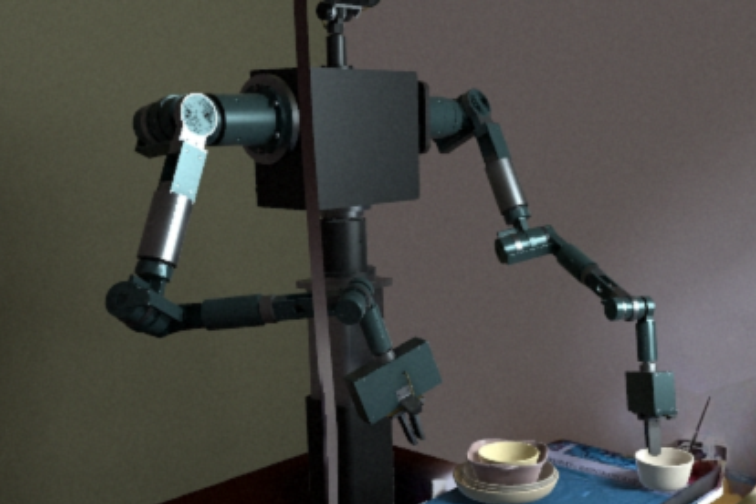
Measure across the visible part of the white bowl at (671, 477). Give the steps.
Actual size ≈ 10.2 cm
Opposite edges: (637, 469), (692, 469)
Apparent size = 692 − 637 = 55 px
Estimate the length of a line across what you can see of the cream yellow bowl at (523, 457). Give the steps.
Actual size ≈ 11.7 cm
Opposite edges: (478, 453), (538, 453)
Apparent size = 538 − 478 = 60 px
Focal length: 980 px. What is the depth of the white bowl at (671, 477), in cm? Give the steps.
Depth = focal length × actual size ÷ apparent size = 980 × 10.2 ÷ 55 = 181.7 cm
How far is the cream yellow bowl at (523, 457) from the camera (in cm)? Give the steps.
Depth = focal length × actual size ÷ apparent size = 980 × 11.7 ÷ 60 = 191.1 cm
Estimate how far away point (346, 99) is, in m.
1.89
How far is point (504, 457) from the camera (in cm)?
194.1
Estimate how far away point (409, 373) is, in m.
1.66
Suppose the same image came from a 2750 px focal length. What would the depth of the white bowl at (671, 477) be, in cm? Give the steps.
Depth = focal length × actual size ÷ apparent size = 2750 × 10.2 ÷ 55 = 510.0 cm
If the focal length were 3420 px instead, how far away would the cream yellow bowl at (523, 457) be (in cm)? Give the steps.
Depth = focal length × actual size ÷ apparent size = 3420 × 11.7 ÷ 60 = 666.9 cm
